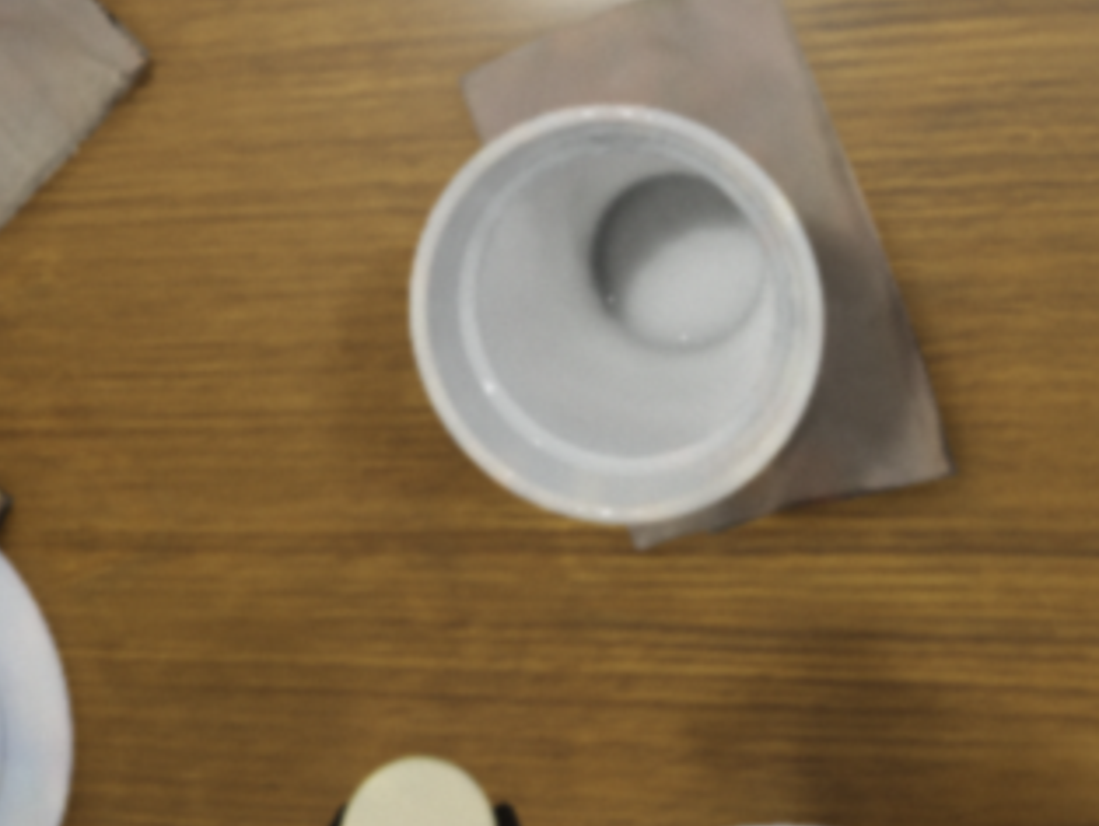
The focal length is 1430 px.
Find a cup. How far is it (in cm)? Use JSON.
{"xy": [614, 330], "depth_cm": 43.1}
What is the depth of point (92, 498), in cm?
50.4
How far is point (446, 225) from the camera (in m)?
0.32
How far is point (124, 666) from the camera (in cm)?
50.6
